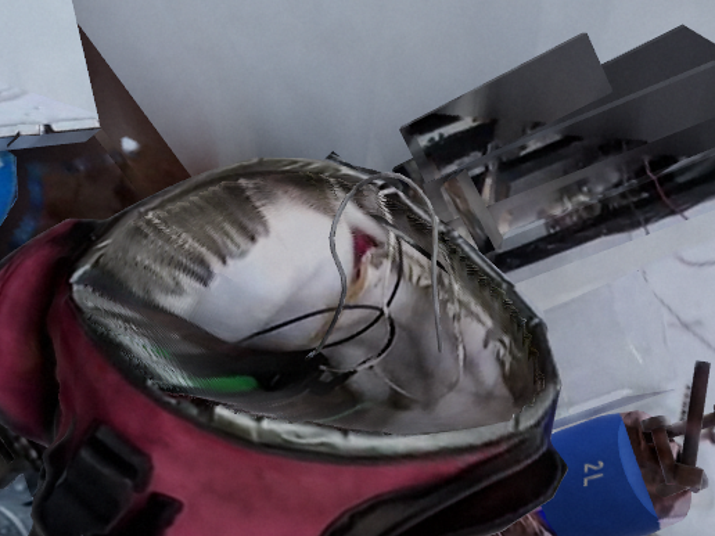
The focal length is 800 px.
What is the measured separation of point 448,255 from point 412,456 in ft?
0.568

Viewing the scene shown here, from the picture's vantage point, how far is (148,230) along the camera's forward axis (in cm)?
47.5

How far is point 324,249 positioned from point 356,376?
10.9 centimetres

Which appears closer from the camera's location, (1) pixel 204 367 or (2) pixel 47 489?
(2) pixel 47 489

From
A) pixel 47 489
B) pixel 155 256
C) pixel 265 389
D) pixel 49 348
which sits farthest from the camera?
pixel 265 389

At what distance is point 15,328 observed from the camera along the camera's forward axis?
0.431m

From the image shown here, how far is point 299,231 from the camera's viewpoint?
24.63 inches

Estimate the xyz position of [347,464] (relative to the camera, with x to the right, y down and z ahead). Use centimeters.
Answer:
(-0.5, 9.9, 40.1)

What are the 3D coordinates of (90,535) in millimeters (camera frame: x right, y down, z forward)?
(-135, 136, 396)

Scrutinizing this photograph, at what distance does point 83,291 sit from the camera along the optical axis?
41.2 centimetres

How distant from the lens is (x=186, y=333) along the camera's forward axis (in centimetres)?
53.6

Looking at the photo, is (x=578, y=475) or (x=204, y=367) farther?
(x=578, y=475)

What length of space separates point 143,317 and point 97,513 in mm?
127

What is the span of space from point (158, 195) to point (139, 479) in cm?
17.4

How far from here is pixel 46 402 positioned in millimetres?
477

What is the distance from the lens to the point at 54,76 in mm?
664

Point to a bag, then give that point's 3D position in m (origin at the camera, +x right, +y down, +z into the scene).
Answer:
(401, 410), at (0.032, 0.107, 0.604)

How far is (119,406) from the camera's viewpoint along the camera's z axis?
392 mm
